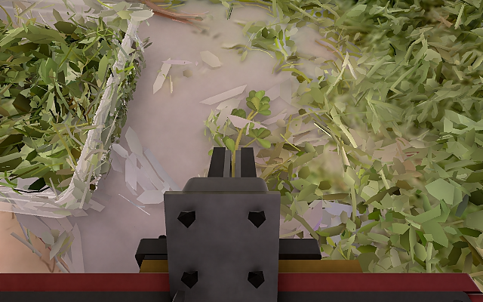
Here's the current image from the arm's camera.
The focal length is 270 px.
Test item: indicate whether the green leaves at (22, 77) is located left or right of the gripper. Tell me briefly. I'd say left.
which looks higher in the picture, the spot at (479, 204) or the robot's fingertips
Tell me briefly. In the picture, the robot's fingertips appear higher than the spot at (479, 204).
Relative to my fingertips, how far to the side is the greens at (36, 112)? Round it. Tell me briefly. 0.11 meters to the left.
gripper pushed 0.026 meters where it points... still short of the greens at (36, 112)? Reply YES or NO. NO
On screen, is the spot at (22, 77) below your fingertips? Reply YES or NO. NO.
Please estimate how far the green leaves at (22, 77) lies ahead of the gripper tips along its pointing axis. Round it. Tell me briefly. 0.02 meters.
